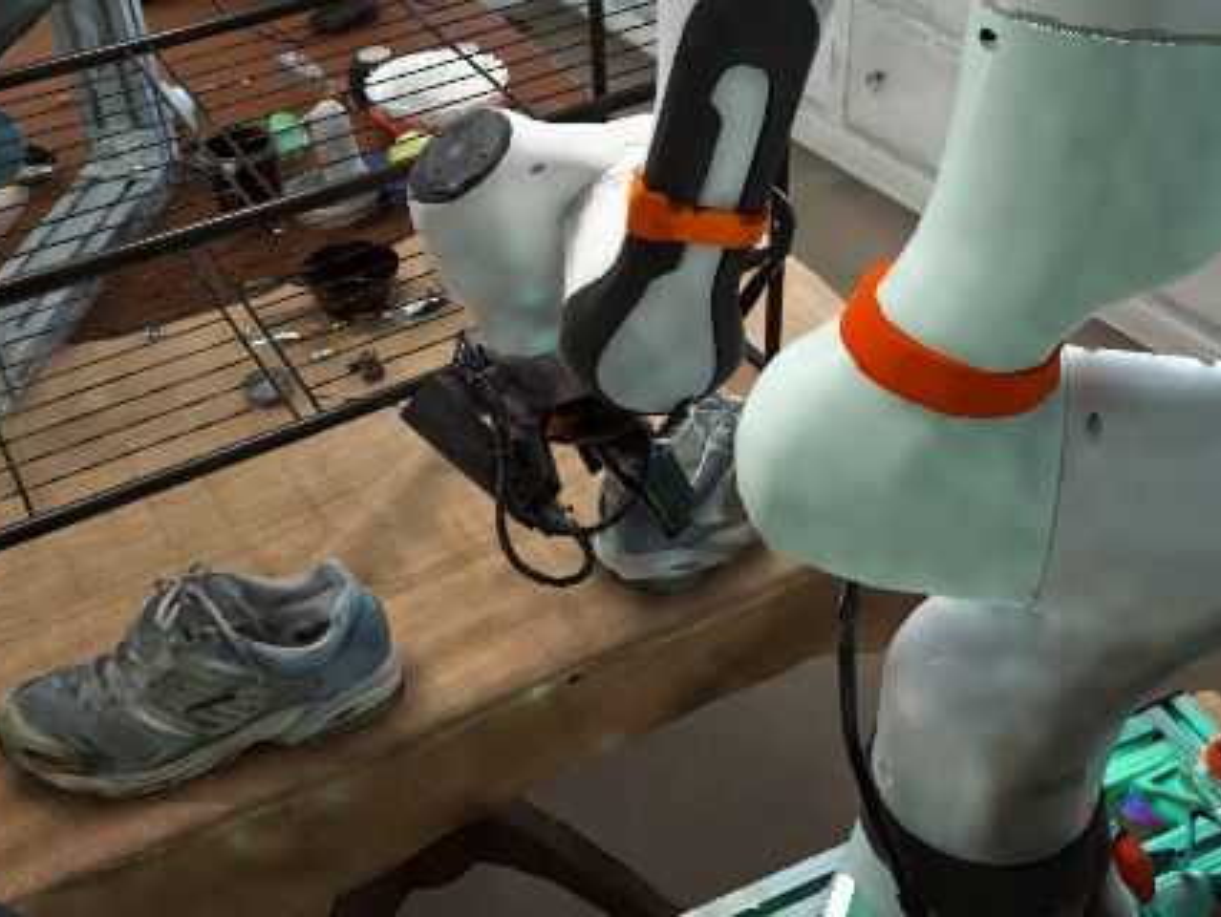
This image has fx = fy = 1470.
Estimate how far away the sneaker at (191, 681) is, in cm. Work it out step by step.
Actual size ≈ 13.4 cm
Edges: (159, 576), (218, 767)
Apparent size = √((218 − 159)² + (767 − 576)²) = 200 px
Depth = focal length × actual size ÷ apparent size = 1470 × 13.4 ÷ 200 = 98.5 cm
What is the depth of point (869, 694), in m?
2.019
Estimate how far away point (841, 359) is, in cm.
57.5
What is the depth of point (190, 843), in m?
0.958
